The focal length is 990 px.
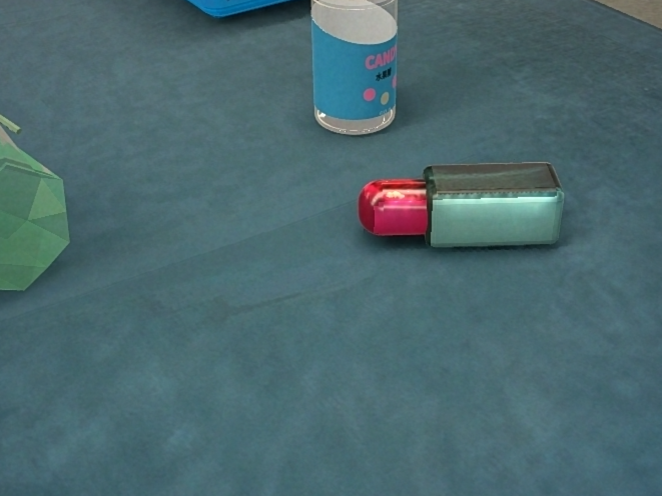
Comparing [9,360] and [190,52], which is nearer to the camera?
[9,360]

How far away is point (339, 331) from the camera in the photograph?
1.599 feet

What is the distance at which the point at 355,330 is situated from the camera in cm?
48.8

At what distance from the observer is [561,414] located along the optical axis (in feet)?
1.437

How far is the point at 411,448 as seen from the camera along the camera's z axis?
1.388 feet

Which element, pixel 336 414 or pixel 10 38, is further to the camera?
pixel 10 38

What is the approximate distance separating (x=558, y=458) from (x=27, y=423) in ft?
0.757

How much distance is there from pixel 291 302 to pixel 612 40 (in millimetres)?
401

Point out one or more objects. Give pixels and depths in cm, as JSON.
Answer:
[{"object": "plastic jar", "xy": [353, 26], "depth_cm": 60.4}, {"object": "red-tipped container", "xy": [496, 220], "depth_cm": 53.0}]

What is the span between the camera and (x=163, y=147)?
0.642 m

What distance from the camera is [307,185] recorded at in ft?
1.969

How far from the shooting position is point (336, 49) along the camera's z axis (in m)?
0.615

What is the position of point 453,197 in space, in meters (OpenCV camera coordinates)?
(0.064, -0.027, 0.523)

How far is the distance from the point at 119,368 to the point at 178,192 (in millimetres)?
157

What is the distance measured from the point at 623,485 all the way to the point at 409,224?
187mm

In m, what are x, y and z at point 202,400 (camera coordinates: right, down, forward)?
(-0.058, 0.069, 0.449)

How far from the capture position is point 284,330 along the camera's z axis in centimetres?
48.9

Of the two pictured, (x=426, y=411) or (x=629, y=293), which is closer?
(x=426, y=411)
